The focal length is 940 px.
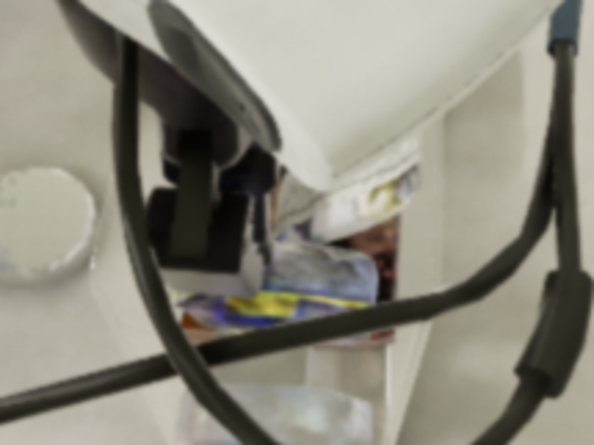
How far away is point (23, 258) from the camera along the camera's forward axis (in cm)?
44.3

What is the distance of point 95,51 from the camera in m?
0.23

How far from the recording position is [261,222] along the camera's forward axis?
11.82 inches

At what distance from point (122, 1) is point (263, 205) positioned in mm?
136

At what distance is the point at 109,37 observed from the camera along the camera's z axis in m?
0.21

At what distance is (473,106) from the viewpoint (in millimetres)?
505

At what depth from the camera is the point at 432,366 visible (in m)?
0.42

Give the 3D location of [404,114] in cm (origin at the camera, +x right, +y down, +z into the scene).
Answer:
(1.8, -1.8, 15.3)

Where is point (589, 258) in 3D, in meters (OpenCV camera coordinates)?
(0.141, 0.017, 0.450)

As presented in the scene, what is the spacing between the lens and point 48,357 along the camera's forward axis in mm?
429

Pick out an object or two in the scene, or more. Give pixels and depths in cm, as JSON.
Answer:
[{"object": "round silver lid", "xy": [51, 230], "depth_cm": 45.1}]

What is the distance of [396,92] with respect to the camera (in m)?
0.15
